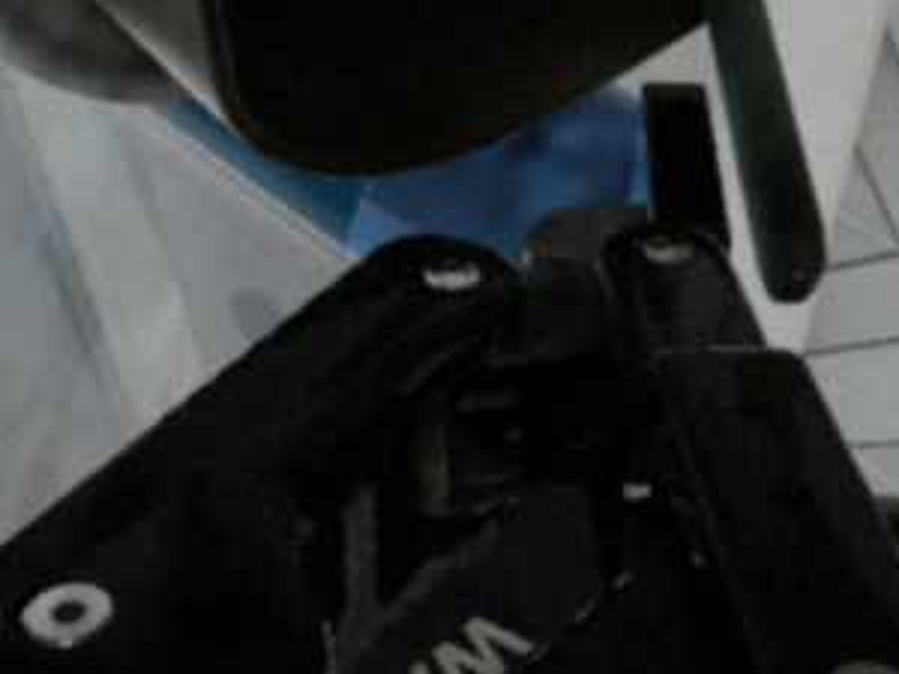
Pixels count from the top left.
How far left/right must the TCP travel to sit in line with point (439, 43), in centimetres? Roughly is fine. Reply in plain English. The lateral offset of point (439, 43) from the gripper fingertips is 5 cm left.
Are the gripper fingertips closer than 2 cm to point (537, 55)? no
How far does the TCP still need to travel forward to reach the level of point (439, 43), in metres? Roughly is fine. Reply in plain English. Along where the gripper points, the separation between its tips and point (439, 43) is 0.04 m.
